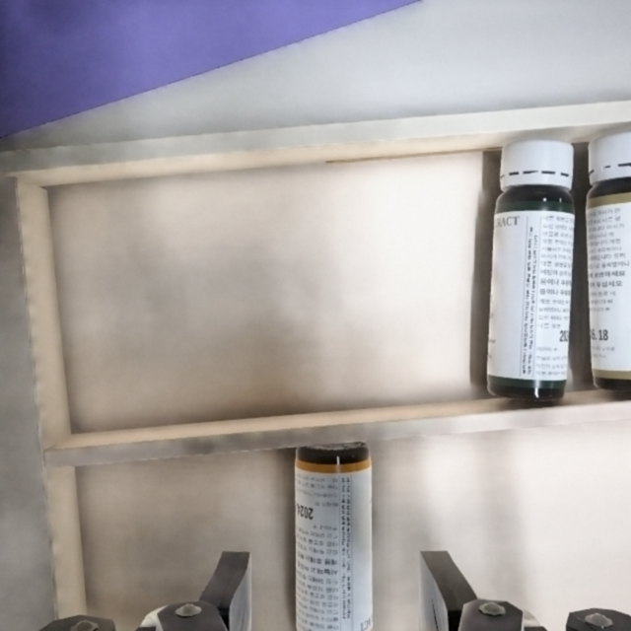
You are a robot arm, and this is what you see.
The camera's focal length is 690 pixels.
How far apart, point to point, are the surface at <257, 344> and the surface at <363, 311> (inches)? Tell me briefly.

Somewhere around 1.4 inches.

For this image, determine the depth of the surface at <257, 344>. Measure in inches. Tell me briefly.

Maybe 9.0 inches.

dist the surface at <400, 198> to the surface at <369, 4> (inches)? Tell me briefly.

Just about 2.5 inches.

